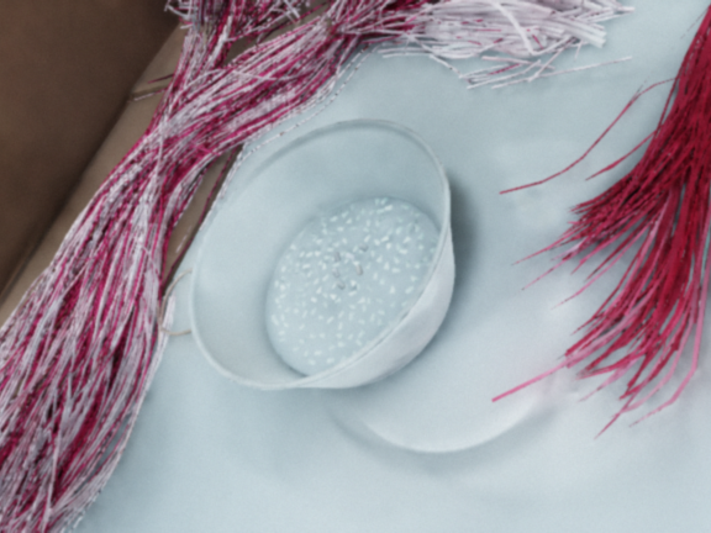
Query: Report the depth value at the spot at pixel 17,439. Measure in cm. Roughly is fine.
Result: 31
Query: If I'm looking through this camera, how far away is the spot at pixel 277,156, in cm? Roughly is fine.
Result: 26
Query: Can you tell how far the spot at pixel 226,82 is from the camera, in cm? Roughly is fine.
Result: 36
